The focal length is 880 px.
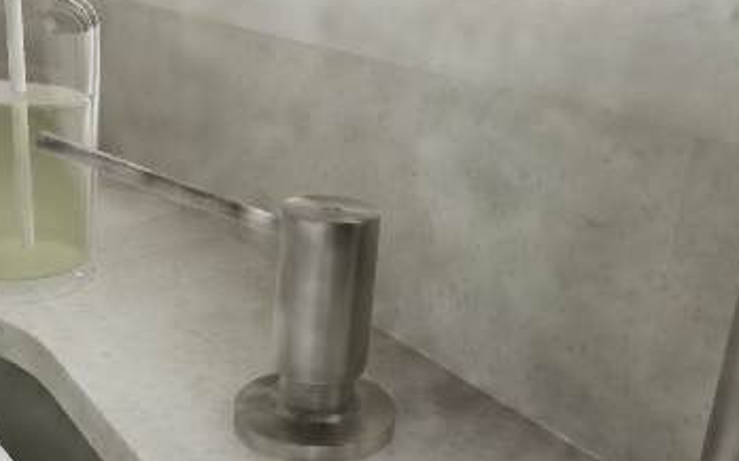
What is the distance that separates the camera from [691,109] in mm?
242

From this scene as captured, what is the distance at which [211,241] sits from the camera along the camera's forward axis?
0.465 metres

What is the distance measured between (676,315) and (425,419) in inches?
3.62

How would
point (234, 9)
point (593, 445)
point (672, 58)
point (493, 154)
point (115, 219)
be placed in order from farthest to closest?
point (115, 219) > point (234, 9) > point (493, 154) > point (593, 445) > point (672, 58)

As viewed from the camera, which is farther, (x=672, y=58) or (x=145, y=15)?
(x=145, y=15)

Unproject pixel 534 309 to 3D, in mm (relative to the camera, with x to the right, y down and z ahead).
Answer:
(56, 27, 298)

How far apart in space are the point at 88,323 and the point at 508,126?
17.9cm

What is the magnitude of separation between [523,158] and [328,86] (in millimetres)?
123

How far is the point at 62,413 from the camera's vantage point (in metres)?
0.320

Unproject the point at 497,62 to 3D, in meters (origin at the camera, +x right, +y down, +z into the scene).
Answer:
(0.045, -0.058, 0.302)

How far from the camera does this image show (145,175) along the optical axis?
25.8 centimetres

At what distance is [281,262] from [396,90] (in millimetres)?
116

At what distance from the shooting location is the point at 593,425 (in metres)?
0.280

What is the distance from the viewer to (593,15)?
0.268 metres

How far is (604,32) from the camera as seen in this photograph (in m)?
0.265

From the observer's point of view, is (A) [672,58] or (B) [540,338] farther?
(B) [540,338]

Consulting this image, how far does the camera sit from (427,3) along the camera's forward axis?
0.330m

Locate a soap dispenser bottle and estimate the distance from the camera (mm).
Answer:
(41, 43), 333 mm
